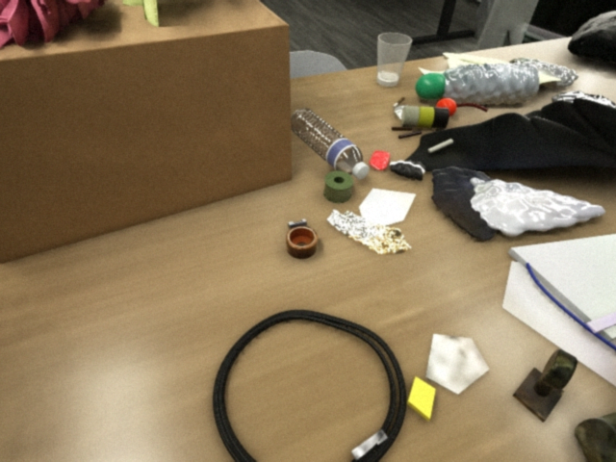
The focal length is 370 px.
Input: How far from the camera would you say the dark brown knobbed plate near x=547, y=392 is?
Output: I'd estimate 40.0 cm.
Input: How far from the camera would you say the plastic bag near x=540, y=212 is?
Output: I'd estimate 58.3 cm.
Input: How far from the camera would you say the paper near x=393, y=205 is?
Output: I'd estimate 63.4 cm.
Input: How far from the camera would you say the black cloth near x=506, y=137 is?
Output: I'd estimate 70.1 cm.
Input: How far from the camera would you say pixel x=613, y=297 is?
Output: I'd estimate 49.8 cm.
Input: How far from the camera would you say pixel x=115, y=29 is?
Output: I'd estimate 46.2 cm.
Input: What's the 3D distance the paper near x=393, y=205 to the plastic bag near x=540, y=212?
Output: About 23.5 cm, straight-line.
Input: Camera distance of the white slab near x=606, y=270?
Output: 53.0 cm from the camera.
